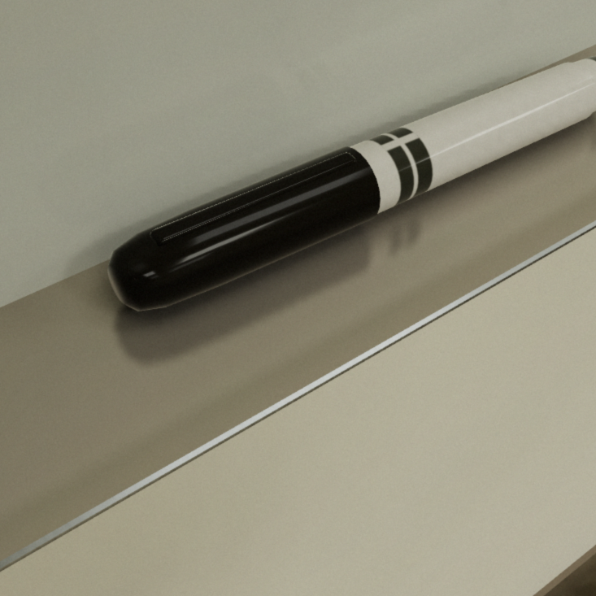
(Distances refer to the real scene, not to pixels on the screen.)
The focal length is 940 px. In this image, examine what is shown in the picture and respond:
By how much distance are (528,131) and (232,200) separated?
86 mm

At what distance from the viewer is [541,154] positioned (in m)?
0.255

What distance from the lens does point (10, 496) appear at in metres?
0.175

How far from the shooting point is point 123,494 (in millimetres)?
163

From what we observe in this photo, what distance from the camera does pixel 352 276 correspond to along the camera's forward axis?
219 mm

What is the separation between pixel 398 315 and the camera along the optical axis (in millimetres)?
212

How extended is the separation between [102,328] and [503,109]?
115 mm

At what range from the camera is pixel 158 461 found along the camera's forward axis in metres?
0.182

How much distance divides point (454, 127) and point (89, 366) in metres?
0.106

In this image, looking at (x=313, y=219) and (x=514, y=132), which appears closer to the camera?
(x=313, y=219)

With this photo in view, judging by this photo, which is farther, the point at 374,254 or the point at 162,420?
the point at 374,254

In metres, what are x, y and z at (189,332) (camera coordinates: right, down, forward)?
(-0.023, 0.007, 0.204)

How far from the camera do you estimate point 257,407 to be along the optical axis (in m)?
0.192

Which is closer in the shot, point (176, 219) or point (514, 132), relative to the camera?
point (176, 219)

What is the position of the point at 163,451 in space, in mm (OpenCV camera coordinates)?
(-26, 30, 184)

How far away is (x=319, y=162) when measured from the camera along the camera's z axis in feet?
0.714
